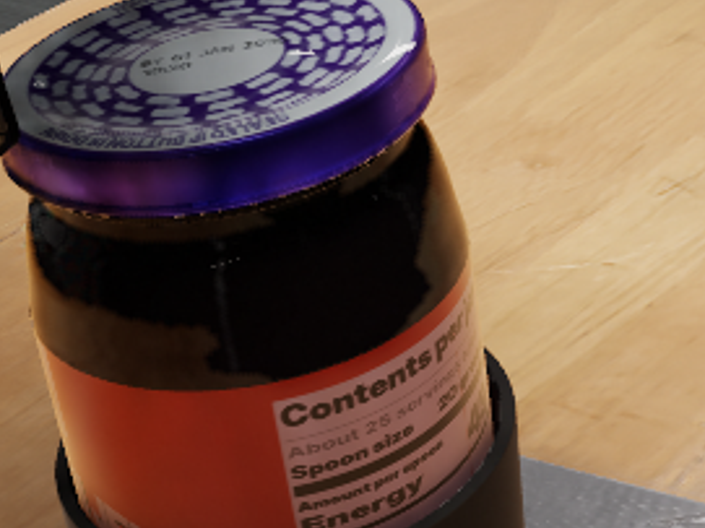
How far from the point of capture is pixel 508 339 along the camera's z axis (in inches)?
16.26

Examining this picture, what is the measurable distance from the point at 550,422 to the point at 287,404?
0.158m

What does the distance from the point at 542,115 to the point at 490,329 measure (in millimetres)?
120

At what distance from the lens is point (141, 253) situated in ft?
0.749

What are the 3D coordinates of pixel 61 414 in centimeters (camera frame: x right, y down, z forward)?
(-4.6, 2.4, 25.6)

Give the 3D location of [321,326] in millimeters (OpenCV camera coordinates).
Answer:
(-4, 9, 231)

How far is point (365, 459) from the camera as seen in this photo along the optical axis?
0.242m

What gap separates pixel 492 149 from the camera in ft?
1.650

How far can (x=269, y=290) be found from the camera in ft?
0.744

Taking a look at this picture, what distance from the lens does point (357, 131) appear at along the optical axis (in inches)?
8.80

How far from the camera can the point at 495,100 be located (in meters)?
0.532

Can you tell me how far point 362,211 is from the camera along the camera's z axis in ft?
0.761

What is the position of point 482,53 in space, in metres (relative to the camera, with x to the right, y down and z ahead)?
(0.043, -0.071, 0.565)

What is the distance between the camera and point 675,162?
47.9 centimetres
